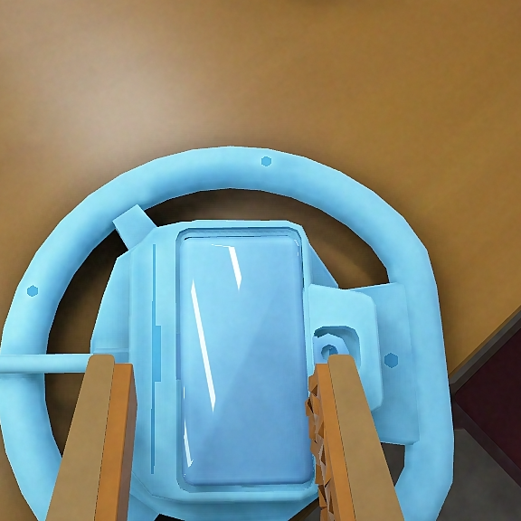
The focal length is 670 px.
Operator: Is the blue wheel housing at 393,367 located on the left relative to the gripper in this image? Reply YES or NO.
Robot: NO
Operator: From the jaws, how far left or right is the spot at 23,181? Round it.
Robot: I'd say 5 cm to the left.
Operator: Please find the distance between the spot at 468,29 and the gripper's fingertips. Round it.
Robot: That's about 13 cm.
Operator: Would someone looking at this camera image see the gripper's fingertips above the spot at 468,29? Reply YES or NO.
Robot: NO.
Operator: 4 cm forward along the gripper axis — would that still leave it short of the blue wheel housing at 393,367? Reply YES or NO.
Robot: NO
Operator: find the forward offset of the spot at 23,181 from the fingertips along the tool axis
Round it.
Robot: It's 7 cm.
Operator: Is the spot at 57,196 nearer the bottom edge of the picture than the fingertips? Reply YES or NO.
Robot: NO.
